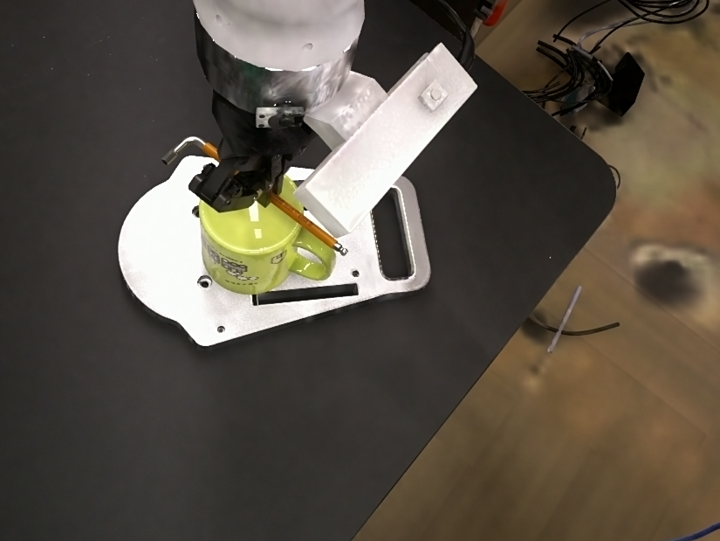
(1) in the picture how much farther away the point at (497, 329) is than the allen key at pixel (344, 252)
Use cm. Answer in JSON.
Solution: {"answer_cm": 15.4}
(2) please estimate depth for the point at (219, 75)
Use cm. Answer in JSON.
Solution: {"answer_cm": 41.7}
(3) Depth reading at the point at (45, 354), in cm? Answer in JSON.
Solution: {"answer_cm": 68.8}
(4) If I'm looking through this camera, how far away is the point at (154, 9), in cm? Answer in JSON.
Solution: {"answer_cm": 83.2}
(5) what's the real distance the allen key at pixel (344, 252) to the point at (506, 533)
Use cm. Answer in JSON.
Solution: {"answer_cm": 101.5}
